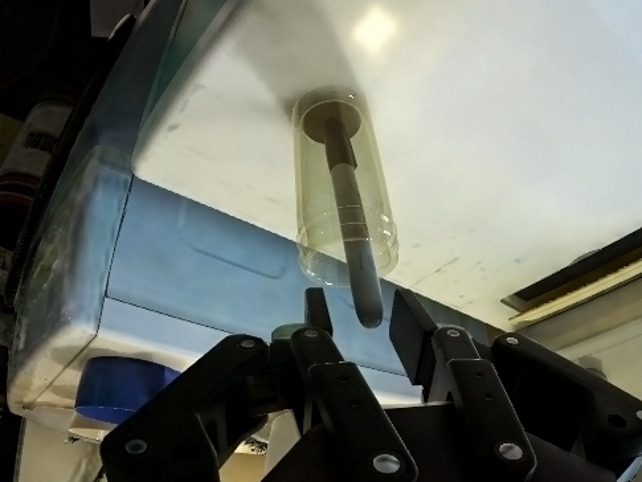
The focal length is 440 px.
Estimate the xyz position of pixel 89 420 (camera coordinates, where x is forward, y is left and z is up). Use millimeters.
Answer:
(437, 270, -209)

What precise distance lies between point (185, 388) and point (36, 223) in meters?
0.499

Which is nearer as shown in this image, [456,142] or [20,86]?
[456,142]

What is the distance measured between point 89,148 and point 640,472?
1033mm

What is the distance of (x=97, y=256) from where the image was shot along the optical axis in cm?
33.0

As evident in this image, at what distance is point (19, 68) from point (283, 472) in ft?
5.100

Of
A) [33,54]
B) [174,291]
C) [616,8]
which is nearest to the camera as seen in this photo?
[616,8]

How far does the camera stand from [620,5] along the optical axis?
0.181 meters

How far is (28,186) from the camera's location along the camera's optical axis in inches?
39.11

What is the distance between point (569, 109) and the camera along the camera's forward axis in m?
0.247

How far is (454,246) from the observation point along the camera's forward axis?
375 mm

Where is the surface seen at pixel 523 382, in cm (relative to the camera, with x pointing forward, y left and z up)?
(12.8, -6.6, -4.4)

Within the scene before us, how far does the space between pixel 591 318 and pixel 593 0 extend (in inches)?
16.54

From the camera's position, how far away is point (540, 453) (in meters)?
0.080

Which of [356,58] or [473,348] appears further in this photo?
[356,58]

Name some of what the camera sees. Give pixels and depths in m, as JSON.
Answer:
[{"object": "clear container", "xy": [344, 188], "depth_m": 0.187}]

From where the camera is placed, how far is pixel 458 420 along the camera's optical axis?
0.304 ft

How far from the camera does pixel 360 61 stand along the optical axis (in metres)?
0.218
